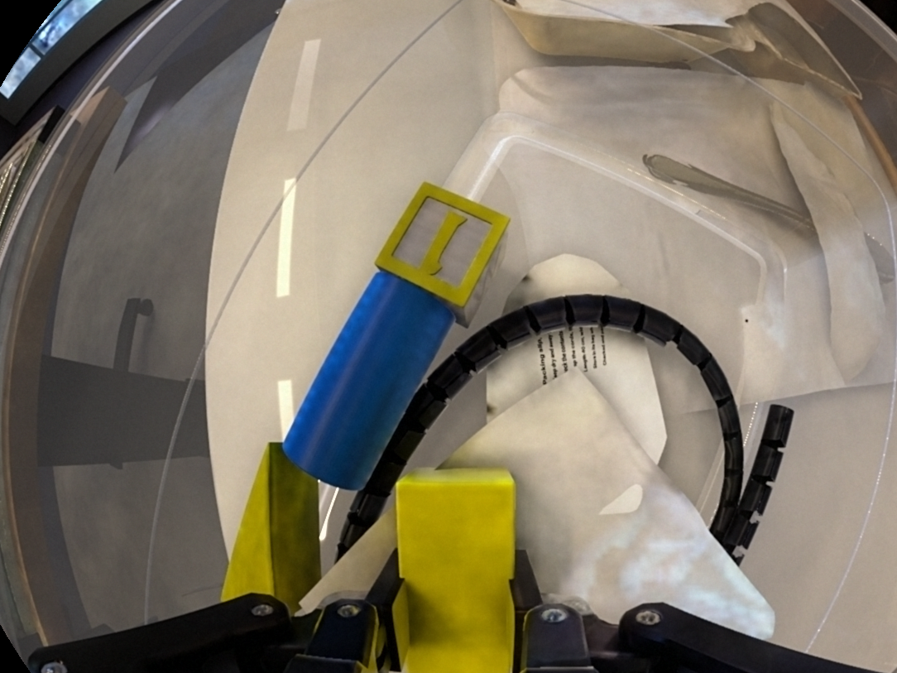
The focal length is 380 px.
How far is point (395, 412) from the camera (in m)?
0.103
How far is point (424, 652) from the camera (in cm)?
8.0
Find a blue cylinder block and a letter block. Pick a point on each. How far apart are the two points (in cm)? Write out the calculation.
Blue cylinder block: pixel (358, 420), depth ≈ 9.6 cm
Letter block: pixel (426, 238), depth ≈ 10.2 cm
Offset across the image ≈ 5.3 cm
Depth offset = 10.2 − 9.6 = 0.6 cm
Total distance = √(offset across the image² + depth offset²) = √(5.3² + 0.6²) = 5.3 cm
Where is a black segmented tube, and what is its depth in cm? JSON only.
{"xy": [474, 351], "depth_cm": 11.5}
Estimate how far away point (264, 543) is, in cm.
9.1
